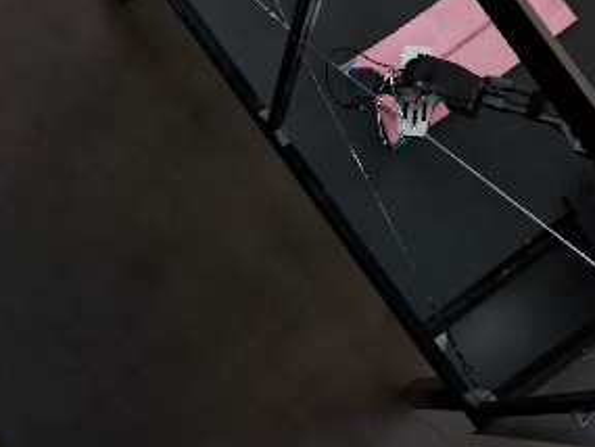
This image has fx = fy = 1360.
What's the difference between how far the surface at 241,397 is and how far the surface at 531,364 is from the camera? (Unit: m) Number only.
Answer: 0.73
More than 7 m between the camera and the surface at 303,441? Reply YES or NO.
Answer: NO
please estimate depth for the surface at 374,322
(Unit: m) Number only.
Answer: 3.06
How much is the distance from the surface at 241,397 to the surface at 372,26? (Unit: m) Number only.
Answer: 1.01
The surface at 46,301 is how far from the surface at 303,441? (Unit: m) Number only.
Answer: 0.64
